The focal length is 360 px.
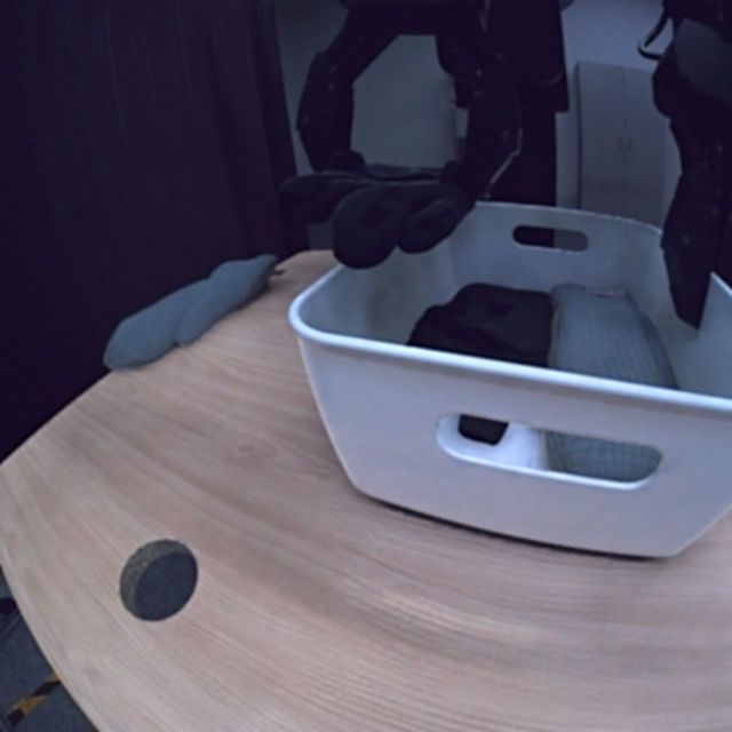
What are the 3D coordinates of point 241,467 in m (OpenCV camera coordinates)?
(-0.075, 0.061, 0.204)

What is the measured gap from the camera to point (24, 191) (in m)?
0.689

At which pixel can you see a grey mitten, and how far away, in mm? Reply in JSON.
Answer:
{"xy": [166, 320], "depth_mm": 352}

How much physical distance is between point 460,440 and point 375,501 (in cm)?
5.4

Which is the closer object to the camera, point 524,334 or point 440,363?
point 440,363

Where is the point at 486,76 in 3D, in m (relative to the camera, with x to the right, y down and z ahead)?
(0.064, -0.155, 0.143)

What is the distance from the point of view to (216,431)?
9.21 inches

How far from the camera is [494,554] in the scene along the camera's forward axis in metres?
0.141

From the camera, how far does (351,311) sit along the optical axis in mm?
178

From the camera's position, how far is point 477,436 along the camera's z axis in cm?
18.2

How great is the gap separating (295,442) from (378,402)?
0.393 feet

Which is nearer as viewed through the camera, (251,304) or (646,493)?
(646,493)

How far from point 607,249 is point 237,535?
0.361 m

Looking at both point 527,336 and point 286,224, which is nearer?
point 527,336

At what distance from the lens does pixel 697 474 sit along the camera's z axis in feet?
0.246

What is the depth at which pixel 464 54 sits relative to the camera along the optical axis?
0.140 meters

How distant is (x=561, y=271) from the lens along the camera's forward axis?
30.1 centimetres

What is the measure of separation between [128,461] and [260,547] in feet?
0.430
